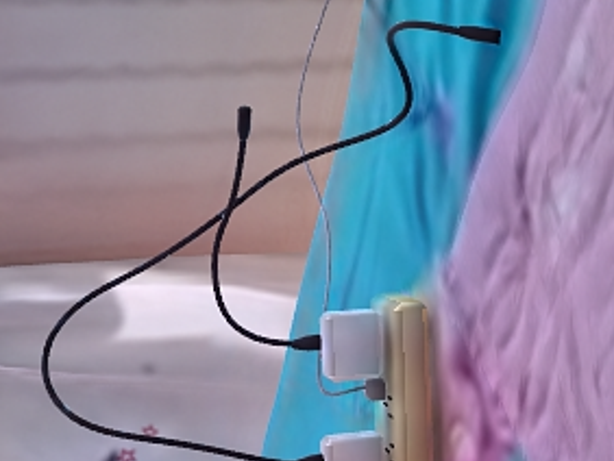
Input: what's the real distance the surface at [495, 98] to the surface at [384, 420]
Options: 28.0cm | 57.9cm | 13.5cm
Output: 28.0cm
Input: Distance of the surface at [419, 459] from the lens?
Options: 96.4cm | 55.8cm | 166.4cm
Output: 96.4cm
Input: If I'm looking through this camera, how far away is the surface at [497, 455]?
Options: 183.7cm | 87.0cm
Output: 87.0cm
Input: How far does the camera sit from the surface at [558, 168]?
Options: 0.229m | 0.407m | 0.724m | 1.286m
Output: 0.724m
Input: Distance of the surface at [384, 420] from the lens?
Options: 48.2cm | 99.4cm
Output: 99.4cm
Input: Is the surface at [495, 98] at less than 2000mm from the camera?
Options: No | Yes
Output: Yes
